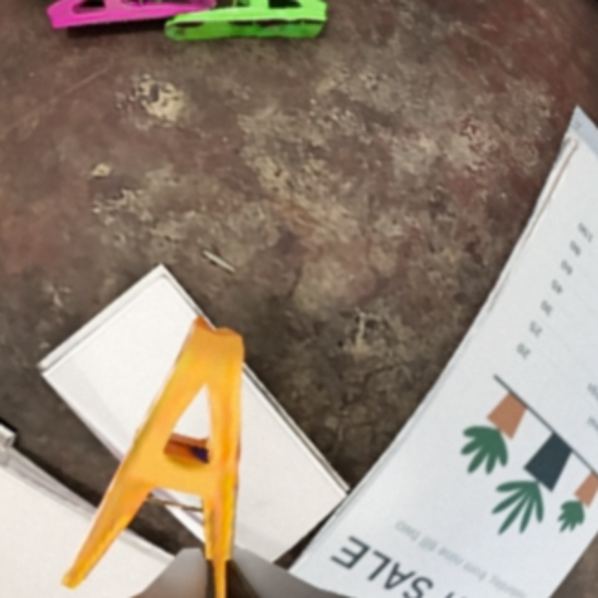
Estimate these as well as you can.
### When you look at this photo, can you tell me which of the two, the spot at pixel x=521, y=265 or the orange clip located at x=211, y=356, is positioned farther away from the camera that took it?
Between the spot at pixel x=521, y=265 and the orange clip located at x=211, y=356, the more distant from the lens is the spot at pixel x=521, y=265.

### The flyer located at x=578, y=305 is how far from the camera (centimeters)?
Judging by eye, the flyer located at x=578, y=305 is 17.5 centimeters from the camera.

### Distance to the spot at pixel x=518, y=376 exceeds distance to the spot at pixel x=140, y=15 by how much (centimeters)?
Along the optical axis, the spot at pixel x=518, y=376 is offset behind the spot at pixel x=140, y=15 by 4.1 centimeters.

